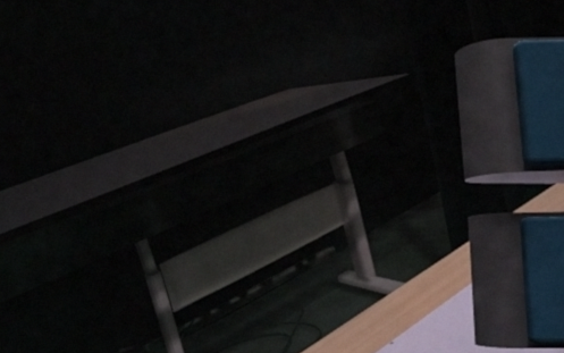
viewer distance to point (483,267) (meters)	0.120
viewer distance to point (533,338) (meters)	0.113
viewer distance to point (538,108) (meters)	0.112
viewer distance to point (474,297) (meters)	0.123
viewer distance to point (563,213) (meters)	0.118
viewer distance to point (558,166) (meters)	0.113
